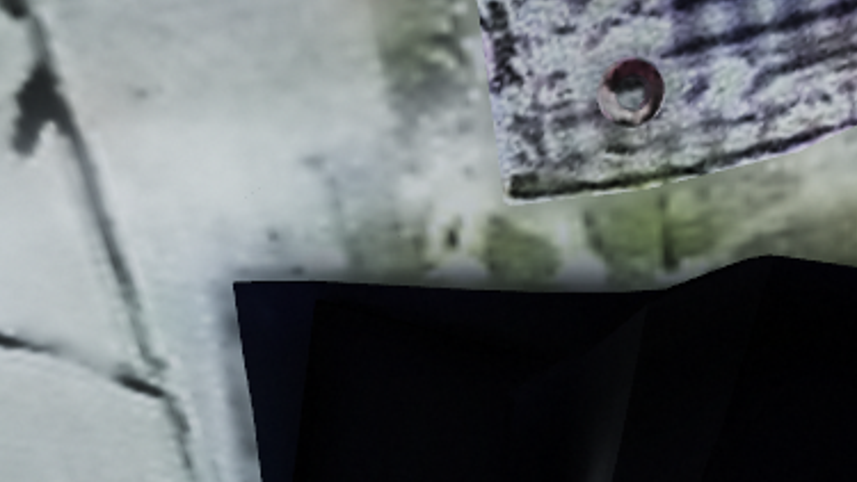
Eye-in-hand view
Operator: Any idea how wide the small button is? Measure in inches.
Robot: 0.5
